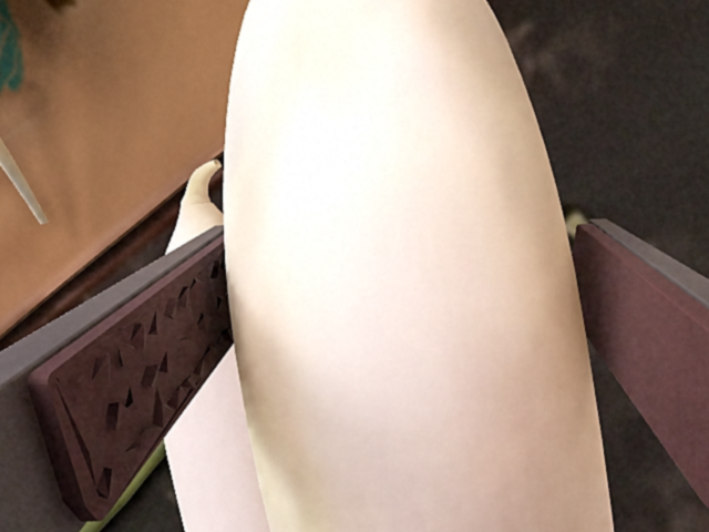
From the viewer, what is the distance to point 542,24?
7.56 inches

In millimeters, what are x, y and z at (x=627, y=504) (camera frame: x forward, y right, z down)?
(211, 137, 119)

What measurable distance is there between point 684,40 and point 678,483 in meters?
0.203

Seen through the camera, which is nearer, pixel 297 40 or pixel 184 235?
pixel 297 40

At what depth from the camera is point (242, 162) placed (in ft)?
0.244

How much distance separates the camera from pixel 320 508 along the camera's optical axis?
0.070 metres

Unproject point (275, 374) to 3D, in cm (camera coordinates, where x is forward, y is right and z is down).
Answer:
(7.2, -1.1, 1.6)

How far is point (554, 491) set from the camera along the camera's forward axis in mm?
67

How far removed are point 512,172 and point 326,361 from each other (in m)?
0.038

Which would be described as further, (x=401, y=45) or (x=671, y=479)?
(x=671, y=479)

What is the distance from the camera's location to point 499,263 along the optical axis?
0.064 meters

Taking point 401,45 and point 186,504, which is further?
point 186,504

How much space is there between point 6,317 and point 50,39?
0.133 meters

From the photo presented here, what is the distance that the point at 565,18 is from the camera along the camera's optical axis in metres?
0.190

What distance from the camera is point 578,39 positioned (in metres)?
0.189

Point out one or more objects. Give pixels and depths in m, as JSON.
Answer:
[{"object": "white radish", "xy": [342, 167], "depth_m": 0.064}]

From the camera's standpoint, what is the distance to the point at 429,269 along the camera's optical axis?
62 mm

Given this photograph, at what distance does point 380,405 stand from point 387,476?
0.010 metres
